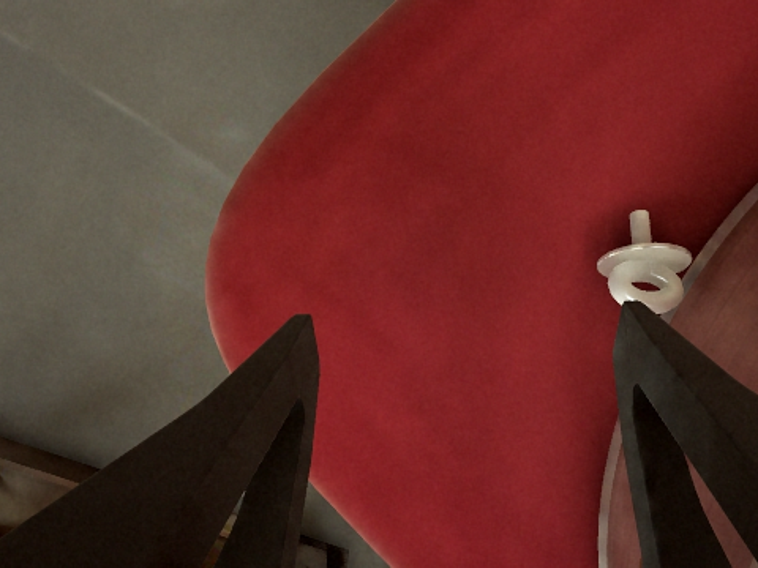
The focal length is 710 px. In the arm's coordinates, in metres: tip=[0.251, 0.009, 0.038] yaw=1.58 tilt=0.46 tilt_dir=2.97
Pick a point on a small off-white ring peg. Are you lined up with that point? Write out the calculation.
Small off-white ring peg: at (665, 256)
Where the gripper would land: (436, 241)
Error right in the picture ≈ 0.065 m
Error up in the picture ≈ -0.002 m
Picture right, in the arm's axes = (cos(yaw), sin(yaw)) = (cos(1.58), sin(1.58)) = (-0.009, 1.000)
Picture up, in the arm's axes = (-sin(yaw), cos(yaw)) = (-1.000, -0.009)
Move = error right × picture right + error up × picture up = 0.065 × (-0.009, 1.000) + (-0.002) × (-1.000, -0.009) = (0.001, 0.065) m
New position = tip + move = (0.251, 0.009) + (0.001, 0.065) = (0.252, 0.074) m
Length of the move = √(0.001² + 0.065²) = 0.065 m
Lined up (within 0.02 m)? 0.065 ≥ 0.02, so no
